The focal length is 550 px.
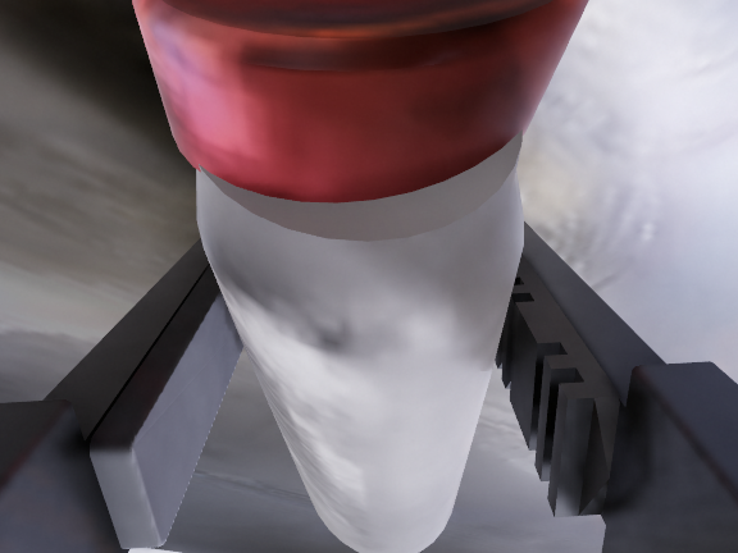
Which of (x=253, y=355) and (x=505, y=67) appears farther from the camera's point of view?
(x=253, y=355)

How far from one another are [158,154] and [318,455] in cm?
6.0

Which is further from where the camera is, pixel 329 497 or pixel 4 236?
pixel 4 236

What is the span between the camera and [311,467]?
7.7cm

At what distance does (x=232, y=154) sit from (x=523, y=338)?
3.1cm

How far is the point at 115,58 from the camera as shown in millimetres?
84

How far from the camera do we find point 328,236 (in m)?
0.038

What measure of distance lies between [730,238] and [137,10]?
0.409 feet

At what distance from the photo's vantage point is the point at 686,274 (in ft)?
0.411

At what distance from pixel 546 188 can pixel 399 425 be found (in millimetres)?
66

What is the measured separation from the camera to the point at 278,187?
0.128 feet

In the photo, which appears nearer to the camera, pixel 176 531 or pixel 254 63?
pixel 254 63

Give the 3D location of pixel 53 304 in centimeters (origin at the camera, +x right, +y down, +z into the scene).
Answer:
(-7.0, 0.6, 12.7)

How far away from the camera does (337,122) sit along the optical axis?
0.033m

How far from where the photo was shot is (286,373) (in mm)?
53

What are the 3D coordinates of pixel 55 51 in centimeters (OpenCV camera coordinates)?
(-4.6, -3.3, 8.3)

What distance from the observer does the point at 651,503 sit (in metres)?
0.035

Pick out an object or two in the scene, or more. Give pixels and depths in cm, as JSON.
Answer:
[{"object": "translucent white cylinder", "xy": [392, 293], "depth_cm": 4.1}]
